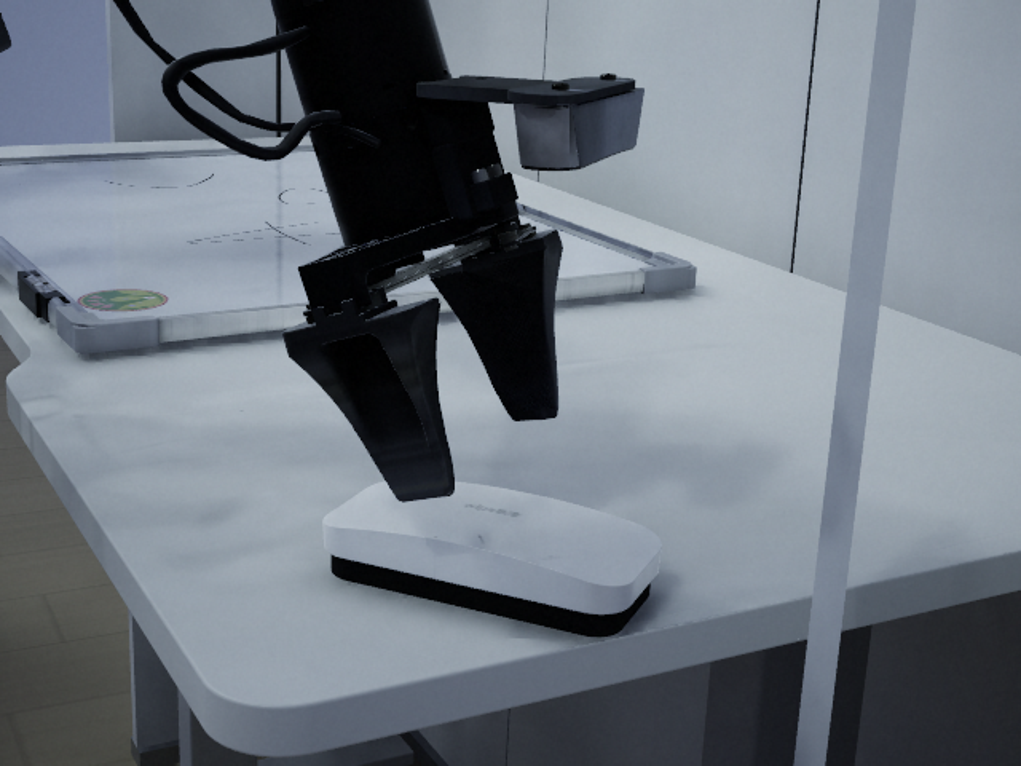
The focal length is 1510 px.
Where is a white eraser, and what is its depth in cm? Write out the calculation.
Pixel: (512, 533)
Edge pixels: (331, 512), (650, 586)
Apparent span = sqrt((650 - 331)^2 + (586 - 512)^2) = 327 px
Physical span: about 13.0 cm
Depth = focal length * physical span / apparent span = 1510 * 13.0 / 327 = 60.0 cm
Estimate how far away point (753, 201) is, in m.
1.186
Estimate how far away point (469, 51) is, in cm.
159.1
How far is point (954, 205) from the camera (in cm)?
99.6
